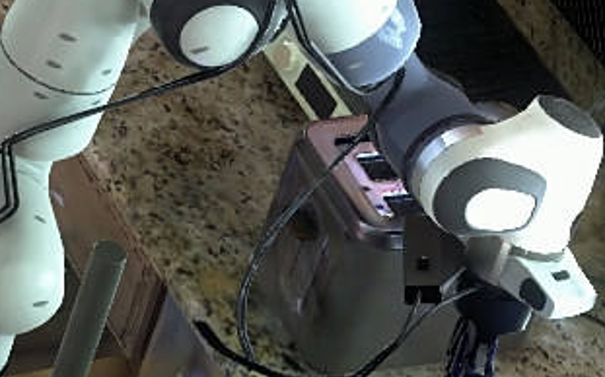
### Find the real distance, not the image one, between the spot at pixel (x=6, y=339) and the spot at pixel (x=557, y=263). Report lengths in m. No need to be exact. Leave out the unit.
0.5

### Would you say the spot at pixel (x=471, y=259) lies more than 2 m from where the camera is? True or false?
True

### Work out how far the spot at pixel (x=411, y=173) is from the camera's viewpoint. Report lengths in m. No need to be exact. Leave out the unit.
3.6

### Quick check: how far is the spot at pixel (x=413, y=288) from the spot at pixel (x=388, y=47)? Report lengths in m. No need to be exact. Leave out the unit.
0.3

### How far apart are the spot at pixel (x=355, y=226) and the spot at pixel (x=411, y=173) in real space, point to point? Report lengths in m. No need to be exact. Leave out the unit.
0.2

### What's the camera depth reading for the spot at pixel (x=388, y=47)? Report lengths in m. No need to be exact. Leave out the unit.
3.4

